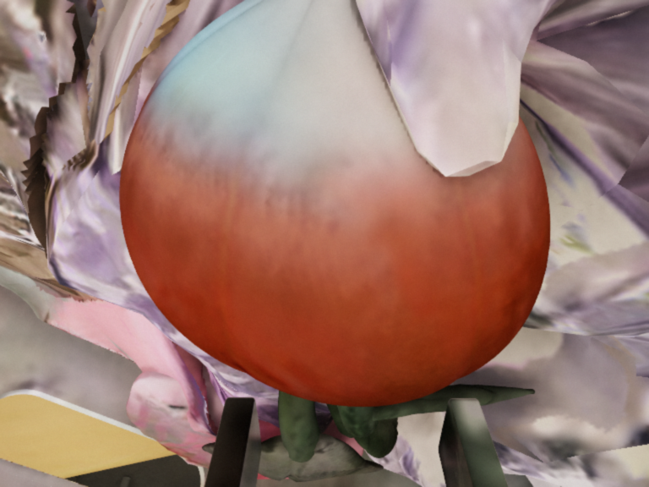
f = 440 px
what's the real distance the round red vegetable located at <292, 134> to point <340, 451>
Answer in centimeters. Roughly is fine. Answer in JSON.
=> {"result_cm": 11}
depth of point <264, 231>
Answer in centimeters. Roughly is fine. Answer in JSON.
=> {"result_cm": 6}
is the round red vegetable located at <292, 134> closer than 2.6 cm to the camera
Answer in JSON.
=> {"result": false}
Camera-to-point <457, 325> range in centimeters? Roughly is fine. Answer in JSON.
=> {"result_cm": 6}
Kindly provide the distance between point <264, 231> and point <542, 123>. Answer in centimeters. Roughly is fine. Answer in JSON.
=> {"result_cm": 7}
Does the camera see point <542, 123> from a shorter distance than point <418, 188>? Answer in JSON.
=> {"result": false}
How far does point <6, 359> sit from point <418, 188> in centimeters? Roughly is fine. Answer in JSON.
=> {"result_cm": 22}
